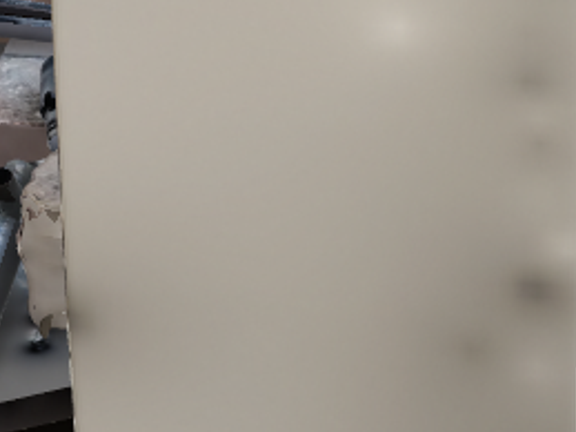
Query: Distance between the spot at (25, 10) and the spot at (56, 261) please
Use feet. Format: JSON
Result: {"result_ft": 1.1}
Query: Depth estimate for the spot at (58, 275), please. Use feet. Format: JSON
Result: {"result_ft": 12.4}
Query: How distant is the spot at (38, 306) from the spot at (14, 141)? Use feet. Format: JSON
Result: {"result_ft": 0.7}
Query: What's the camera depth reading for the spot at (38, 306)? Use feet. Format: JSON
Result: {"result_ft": 12.5}
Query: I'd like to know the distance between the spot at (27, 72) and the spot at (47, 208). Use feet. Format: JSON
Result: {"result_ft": 0.9}
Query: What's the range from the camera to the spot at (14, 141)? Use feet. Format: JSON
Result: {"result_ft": 13.0}
